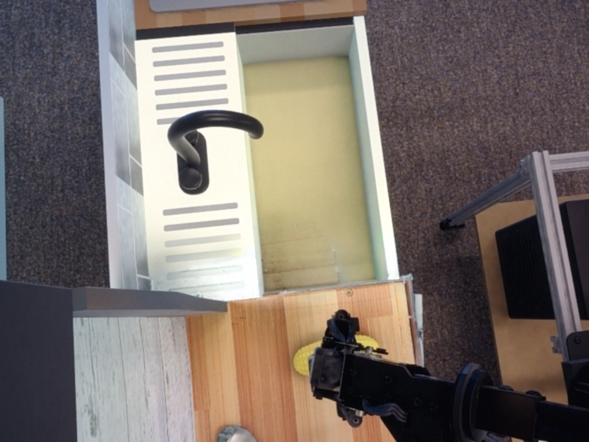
Operator: How much distance separates the camera from the spot at pixel x=587, y=208?
Robot: 27.8 inches
Operator: How far is the spot at pixel x=588, y=225 located from the spot at pixel x=389, y=36?
Robot: 27.1 inches
Operator: Depth-wise, which is further back, the spot at pixel x=500, y=251 or the spot at pixel x=66, y=272?
Robot: The spot at pixel x=66, y=272
Operator: State how much farther from the camera the spot at pixel x=389, y=36 is than the spot at pixel x=588, y=225.
Robot: 20.4 inches
Operator: Estimate the camera's range to the spot at pixel x=513, y=326.
Robot: 37.1 inches
